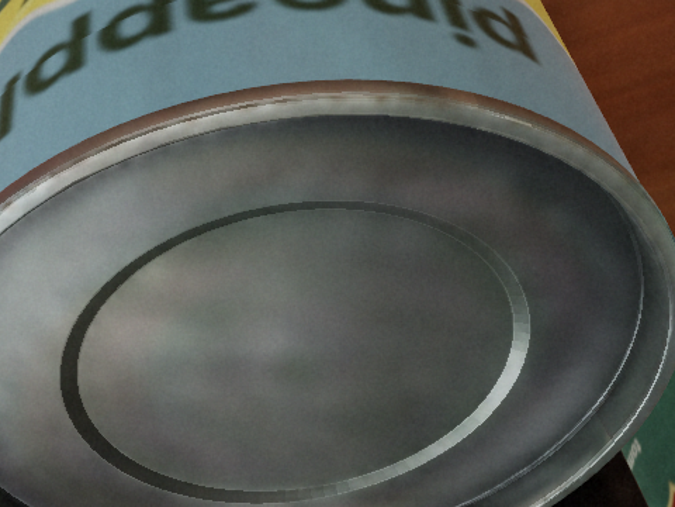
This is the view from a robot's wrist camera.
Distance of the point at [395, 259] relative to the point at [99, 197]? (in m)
0.024 metres.

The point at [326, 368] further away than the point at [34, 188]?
Yes.

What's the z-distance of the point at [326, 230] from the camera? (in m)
0.080 metres.

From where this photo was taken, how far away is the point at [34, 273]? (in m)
0.077 metres.

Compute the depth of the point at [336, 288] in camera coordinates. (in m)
0.085 metres.

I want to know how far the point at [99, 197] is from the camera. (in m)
0.073 metres.

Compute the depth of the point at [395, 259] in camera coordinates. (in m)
0.083 metres.

